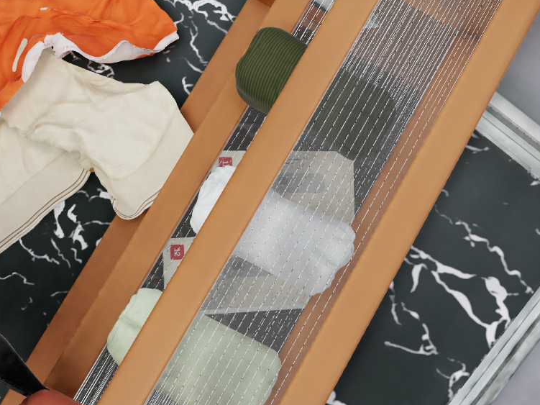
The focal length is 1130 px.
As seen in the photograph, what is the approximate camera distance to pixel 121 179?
86.2cm

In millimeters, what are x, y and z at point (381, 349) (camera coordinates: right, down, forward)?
(87, 116, 879)

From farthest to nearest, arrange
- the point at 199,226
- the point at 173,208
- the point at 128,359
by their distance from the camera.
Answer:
the point at 173,208
the point at 199,226
the point at 128,359

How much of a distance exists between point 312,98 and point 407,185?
2.78 inches

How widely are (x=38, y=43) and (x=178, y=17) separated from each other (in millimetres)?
119

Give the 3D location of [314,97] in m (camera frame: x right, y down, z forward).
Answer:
(0.024, -0.058, 0.616)

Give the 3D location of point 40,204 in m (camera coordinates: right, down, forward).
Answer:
(-0.180, 0.002, 0.889)

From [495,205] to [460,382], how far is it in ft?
0.477

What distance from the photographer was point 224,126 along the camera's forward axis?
2.444ft

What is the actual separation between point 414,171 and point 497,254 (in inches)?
12.35

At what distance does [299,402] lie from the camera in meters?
0.581

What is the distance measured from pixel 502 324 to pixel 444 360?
55 mm

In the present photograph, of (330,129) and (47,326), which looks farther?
(47,326)

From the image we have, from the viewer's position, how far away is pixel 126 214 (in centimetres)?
86.1

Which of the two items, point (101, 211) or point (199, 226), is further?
point (101, 211)

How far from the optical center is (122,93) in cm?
88.5

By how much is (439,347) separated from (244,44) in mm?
286

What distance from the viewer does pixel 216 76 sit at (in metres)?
0.893

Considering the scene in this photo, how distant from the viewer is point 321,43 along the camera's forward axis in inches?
24.53

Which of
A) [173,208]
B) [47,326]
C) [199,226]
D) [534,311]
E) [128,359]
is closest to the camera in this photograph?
[128,359]

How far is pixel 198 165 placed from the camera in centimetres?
73.9

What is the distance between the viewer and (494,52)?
0.623m
